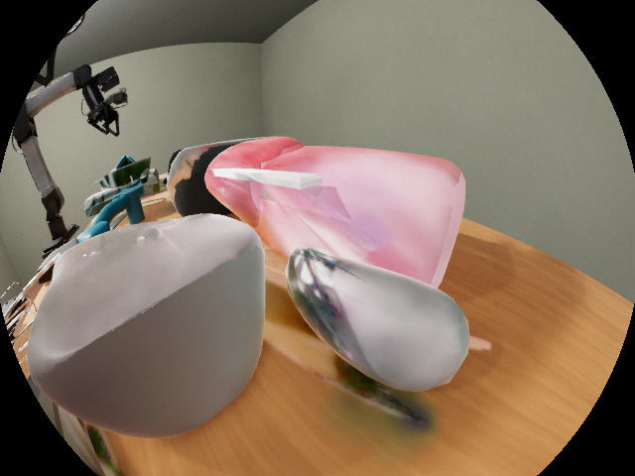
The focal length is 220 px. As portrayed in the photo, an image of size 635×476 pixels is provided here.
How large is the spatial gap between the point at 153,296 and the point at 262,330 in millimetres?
79

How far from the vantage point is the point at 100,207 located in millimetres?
534

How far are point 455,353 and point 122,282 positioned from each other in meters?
0.167

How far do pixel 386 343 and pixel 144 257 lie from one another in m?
0.137

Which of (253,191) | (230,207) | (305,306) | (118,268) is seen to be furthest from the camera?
(230,207)

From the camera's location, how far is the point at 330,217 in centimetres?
19.3

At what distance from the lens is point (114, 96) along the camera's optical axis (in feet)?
1.173

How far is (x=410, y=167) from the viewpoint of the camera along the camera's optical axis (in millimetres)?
150

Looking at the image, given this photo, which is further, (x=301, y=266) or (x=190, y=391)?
(x=301, y=266)

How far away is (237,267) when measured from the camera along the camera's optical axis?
9.5cm

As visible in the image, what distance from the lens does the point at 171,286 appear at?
73 mm

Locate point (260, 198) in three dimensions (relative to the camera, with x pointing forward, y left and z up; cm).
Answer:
(24.1, 6.4, 4.4)

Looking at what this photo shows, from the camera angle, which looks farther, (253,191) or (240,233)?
(253,191)

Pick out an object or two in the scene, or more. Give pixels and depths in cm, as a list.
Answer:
- plastic wrapped package (164,362): 7.0 cm

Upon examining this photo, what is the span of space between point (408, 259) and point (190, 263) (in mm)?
147

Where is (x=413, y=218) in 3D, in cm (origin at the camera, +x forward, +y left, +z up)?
(14.7, -6.8, 1.4)

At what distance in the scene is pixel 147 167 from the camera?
2.284ft

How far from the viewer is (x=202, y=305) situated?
83 millimetres
